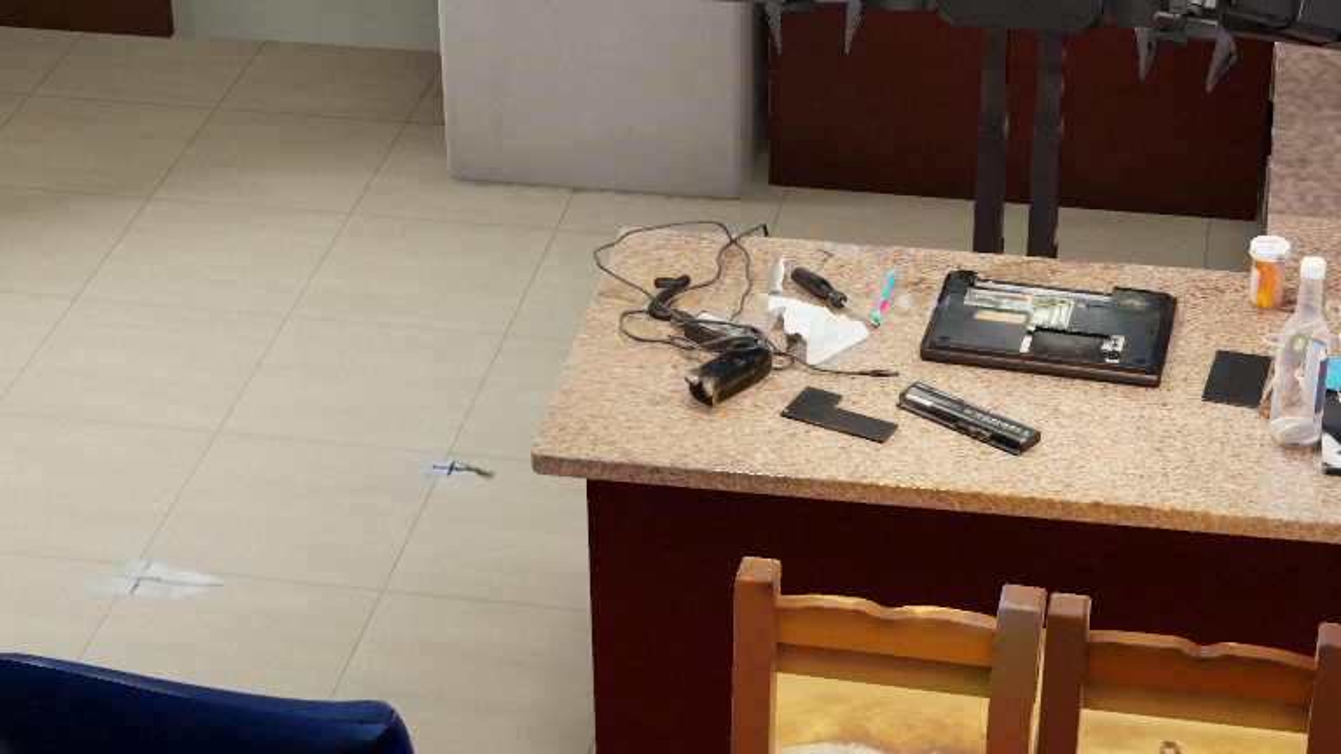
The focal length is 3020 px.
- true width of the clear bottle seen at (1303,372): 0.07m
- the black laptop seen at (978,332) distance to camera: 4.34m
